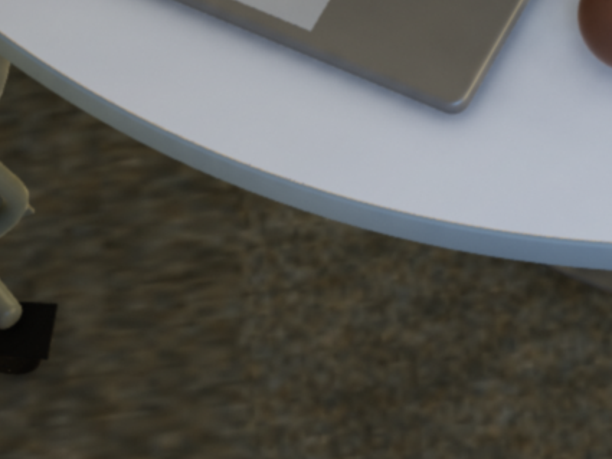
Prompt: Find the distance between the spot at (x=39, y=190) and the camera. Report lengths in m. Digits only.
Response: 3.55

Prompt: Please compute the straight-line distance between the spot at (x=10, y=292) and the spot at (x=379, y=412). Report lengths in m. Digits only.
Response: 0.30

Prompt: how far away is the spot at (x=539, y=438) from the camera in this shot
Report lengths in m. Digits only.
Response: 3.39

